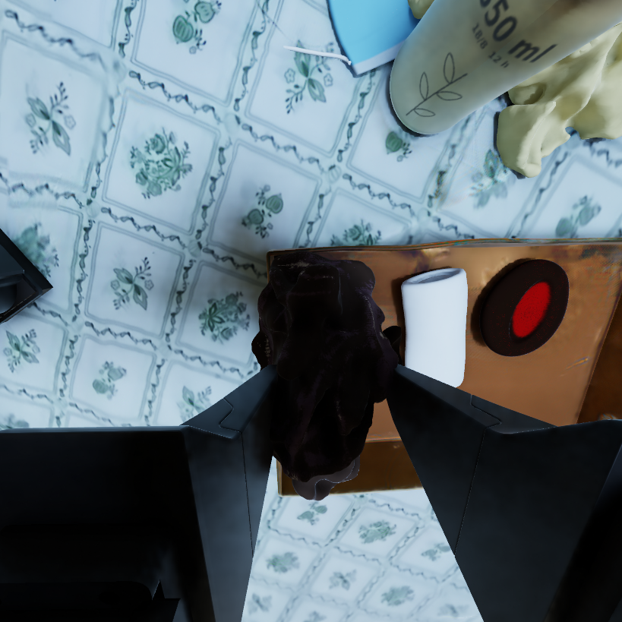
the white cylinder near <430, 341> distance from the dark crumpled cloth near <342, 386> (millimeters): 195
camera depth of the dark crumpled cloth near <342, 386> (millimeters): 87
depth to the spot at <201, 225> (millimeters): 246
shallower of the spot at <298, 561> and the white cylinder near <430, 341>: white cylinder near <430, 341>
the spot at <524, 396> range from camera (millimeters): 315
the spot at <585, 160> range from camera (millimeters): 264
real distance the spot at <457, 80> to the spot at <179, 389> (millimeters): 315
